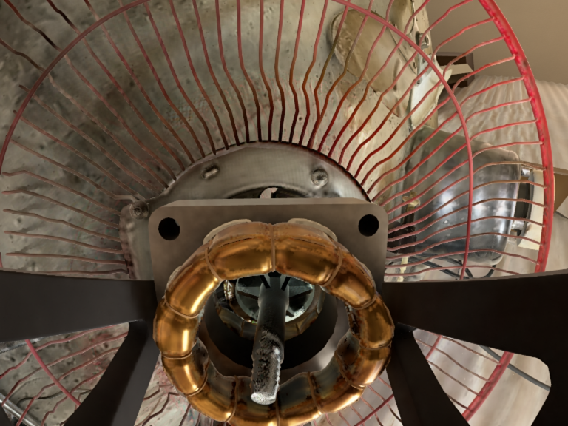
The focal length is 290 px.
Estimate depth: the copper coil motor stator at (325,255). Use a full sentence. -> The distance from the camera to the copper coil motor stator at (325,255) is 5.4 cm.
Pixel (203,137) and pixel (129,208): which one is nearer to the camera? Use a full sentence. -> Between pixel (203,137) and pixel (129,208), the lens is nearest to pixel (129,208).
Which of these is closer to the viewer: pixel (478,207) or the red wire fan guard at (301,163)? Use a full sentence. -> Of pixel (478,207) and the red wire fan guard at (301,163), the one in front from the camera's view is the red wire fan guard at (301,163).
